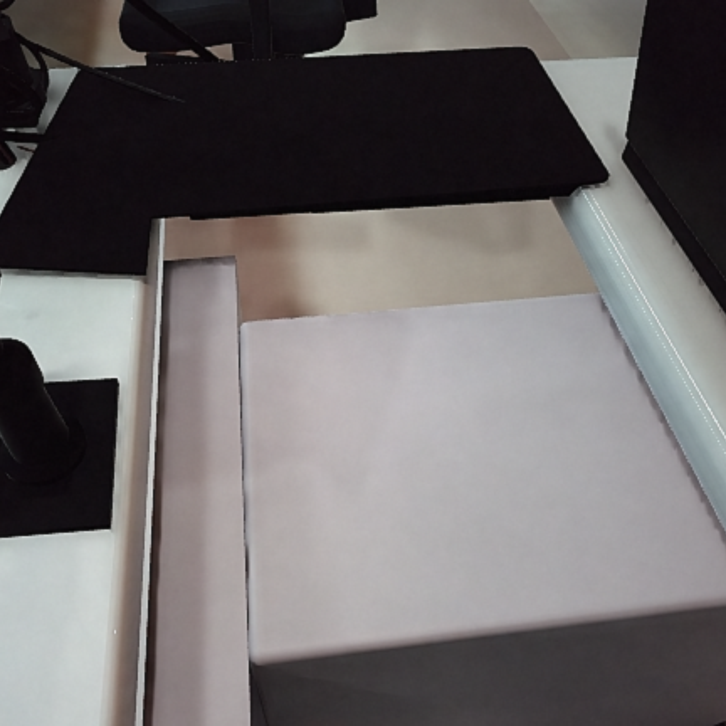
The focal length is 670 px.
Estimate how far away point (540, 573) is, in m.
0.327
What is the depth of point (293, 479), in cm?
35.6
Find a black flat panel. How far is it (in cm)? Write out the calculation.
Position in the image: (108, 153)
Opposite edges: (20, 176), (593, 146)
Size in the image = √((593 - 20)² + (176 - 146)²) = 574 px
Physical size ≈ 39.1 cm
Depth = focal length · physical size / size in the image = 670 · 39.1 / 574 = 45.6 cm
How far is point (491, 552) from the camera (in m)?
0.334
